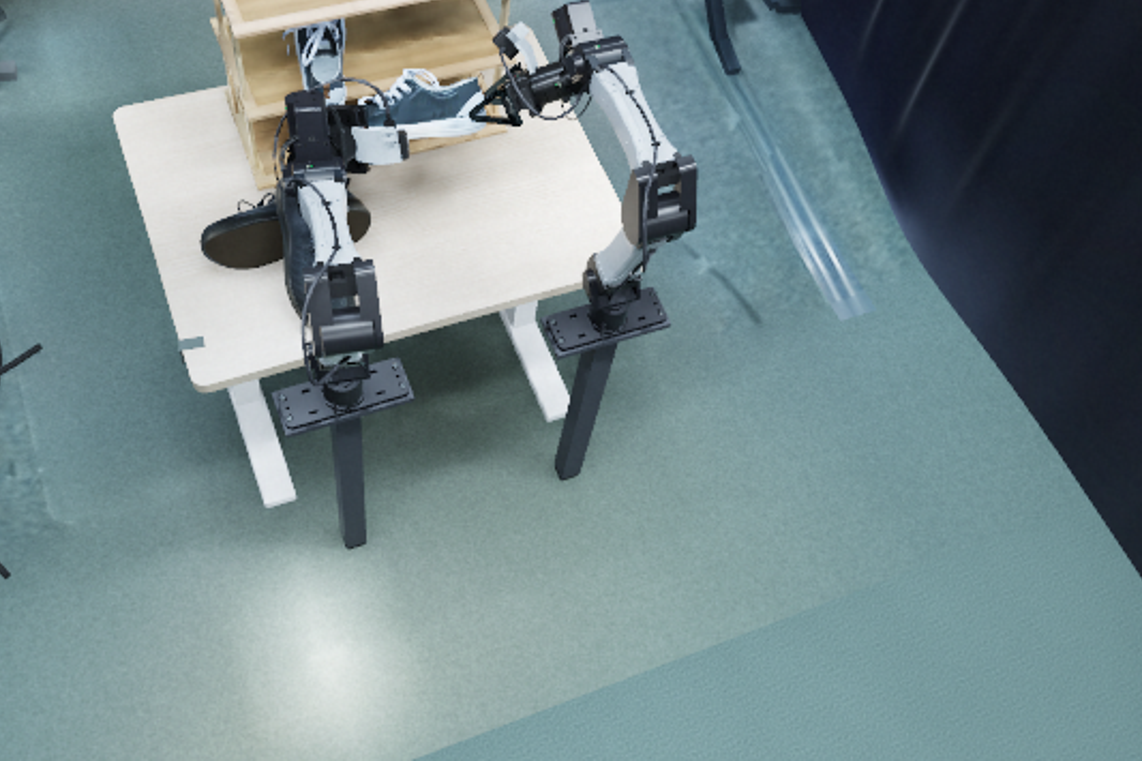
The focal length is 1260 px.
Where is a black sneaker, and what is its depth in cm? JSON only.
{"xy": [230, 239], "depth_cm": 204.8}
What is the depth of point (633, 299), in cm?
206.4
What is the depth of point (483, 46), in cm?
217.7
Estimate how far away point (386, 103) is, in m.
1.85
